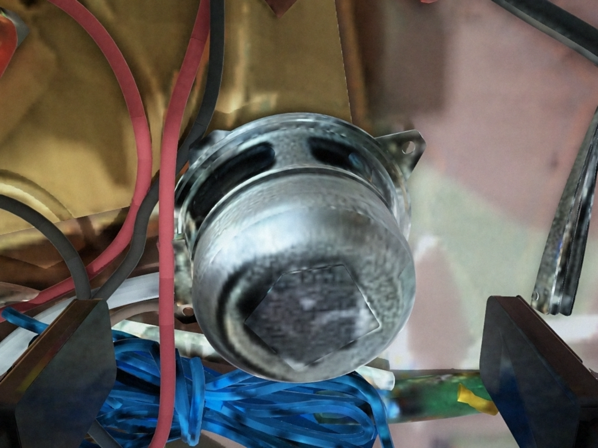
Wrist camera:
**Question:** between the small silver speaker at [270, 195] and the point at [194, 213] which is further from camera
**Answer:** the point at [194, 213]

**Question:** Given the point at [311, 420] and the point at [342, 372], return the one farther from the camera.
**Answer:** the point at [311, 420]

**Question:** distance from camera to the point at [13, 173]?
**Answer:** 6.6 inches

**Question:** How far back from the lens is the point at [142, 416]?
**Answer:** 6.9 inches

